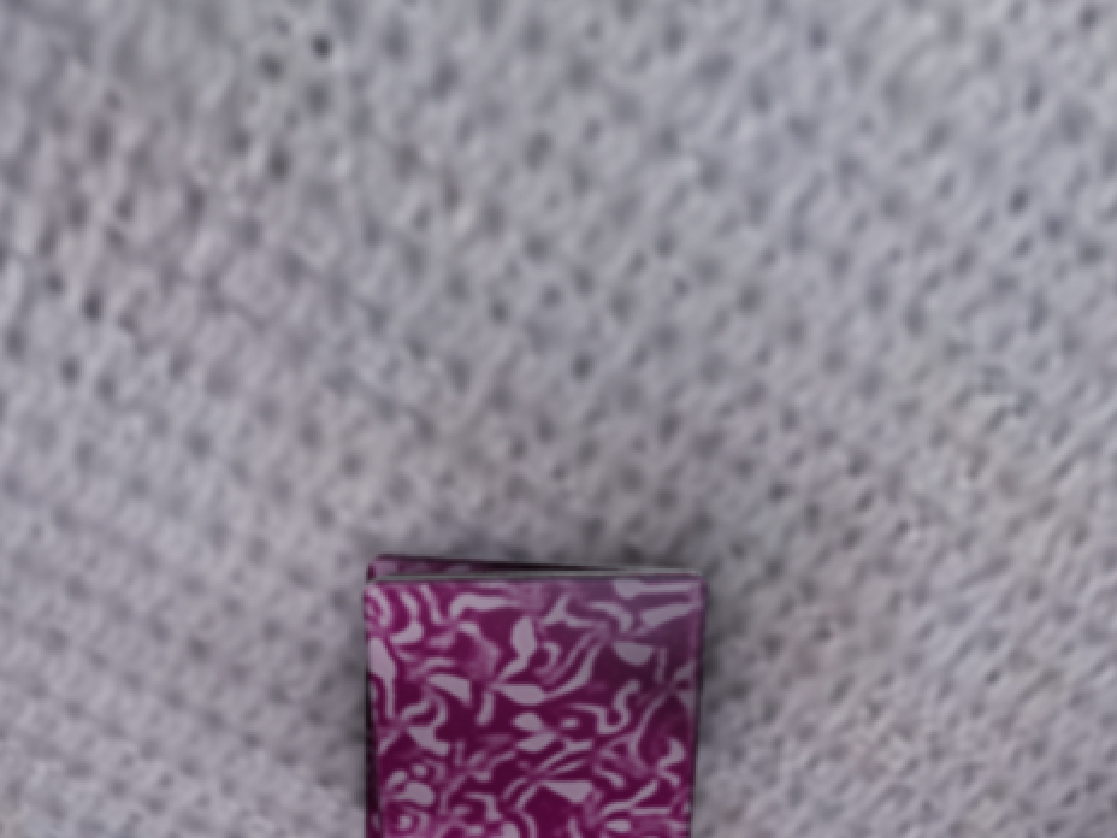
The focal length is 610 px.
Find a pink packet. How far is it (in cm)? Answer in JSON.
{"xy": [504, 685], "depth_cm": 10.4}
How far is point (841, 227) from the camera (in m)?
0.093
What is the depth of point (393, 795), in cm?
10.9
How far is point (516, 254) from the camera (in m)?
0.094
